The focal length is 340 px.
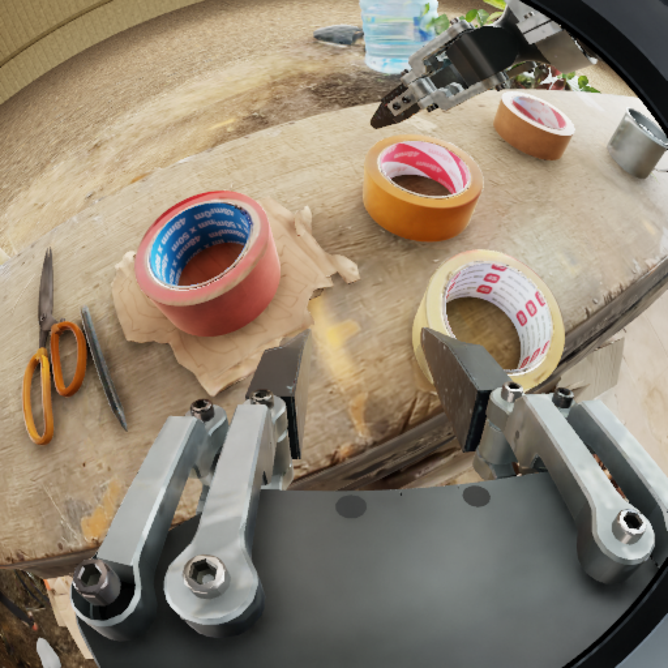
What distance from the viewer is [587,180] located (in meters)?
0.323

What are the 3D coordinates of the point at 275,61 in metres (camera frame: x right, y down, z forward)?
(-0.216, -1.013, 0.985)

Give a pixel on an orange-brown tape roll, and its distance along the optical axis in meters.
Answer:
(519,129), 0.316 meters

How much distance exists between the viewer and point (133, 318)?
249mm

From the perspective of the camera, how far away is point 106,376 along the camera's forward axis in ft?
0.744

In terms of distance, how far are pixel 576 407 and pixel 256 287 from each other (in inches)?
7.76

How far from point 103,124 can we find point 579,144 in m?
1.410

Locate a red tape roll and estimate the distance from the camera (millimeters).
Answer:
(159, 262), 228 millimeters

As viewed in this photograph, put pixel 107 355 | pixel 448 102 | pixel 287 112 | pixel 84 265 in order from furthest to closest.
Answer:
1. pixel 287 112
2. pixel 84 265
3. pixel 107 355
4. pixel 448 102

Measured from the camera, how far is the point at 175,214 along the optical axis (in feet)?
0.753

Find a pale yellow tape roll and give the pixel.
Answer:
[505, 288]

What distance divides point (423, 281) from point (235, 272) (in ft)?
0.471

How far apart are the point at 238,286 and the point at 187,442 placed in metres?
0.162

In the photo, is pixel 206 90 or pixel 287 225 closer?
pixel 287 225

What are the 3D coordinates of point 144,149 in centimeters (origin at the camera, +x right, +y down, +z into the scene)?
(-54.5, -53.0, 78.2)

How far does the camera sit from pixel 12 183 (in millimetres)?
838

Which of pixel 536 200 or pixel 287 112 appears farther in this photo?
pixel 287 112

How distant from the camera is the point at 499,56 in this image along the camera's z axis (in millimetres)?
108

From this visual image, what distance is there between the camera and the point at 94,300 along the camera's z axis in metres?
0.265

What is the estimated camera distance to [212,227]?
25.6 cm

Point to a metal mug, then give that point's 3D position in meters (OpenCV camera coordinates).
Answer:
(630, 144), at (0.423, -0.271, 0.304)

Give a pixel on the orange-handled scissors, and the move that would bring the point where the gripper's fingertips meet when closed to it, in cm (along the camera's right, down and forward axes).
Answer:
(45, 299), offset (-30.7, -3.5, 12.3)

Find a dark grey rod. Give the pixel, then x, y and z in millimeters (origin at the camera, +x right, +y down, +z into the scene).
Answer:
(99, 360), at (-189, 22, 232)
